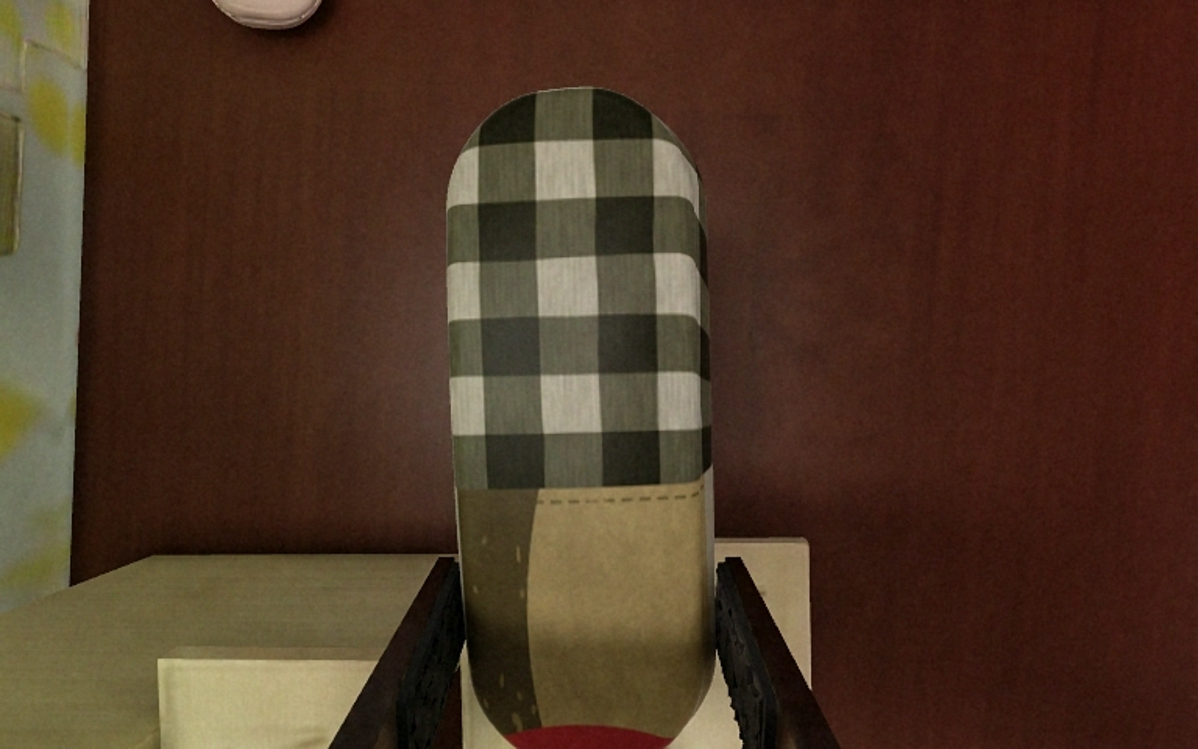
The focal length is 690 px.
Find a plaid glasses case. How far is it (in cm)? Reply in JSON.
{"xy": [557, 645], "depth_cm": 16.0}
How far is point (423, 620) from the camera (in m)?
0.146
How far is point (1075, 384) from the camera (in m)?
0.335
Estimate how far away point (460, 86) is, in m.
0.357
